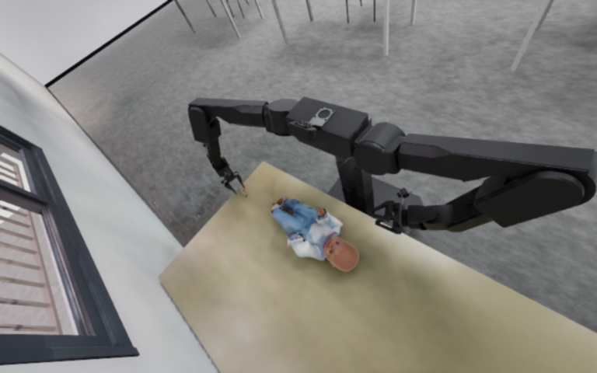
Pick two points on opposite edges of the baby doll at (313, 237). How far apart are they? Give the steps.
Actual size ≈ 21.0 cm
Edges: (307, 257), (323, 207)
Apparent size = √((323 - 307)² + (257 - 207)²) = 52 px
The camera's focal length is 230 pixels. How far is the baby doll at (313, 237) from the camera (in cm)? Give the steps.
Depth = focal length · actual size / apparent size = 230 · 21.0 / 52 = 92.9 cm
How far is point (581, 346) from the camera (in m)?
0.64
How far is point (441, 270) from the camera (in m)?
0.82
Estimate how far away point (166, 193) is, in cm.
260.3
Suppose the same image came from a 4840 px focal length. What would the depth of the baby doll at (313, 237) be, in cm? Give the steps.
Depth = focal length · actual size / apparent size = 4840 · 21.0 / 52 = 1954.6 cm
